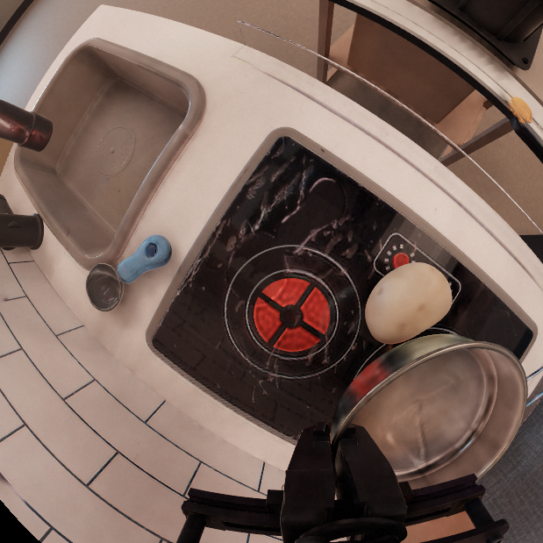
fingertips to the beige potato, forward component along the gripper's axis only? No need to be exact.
0.04 m.

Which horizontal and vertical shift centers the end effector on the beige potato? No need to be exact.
Right: 0.04 m and up: 0.06 m.

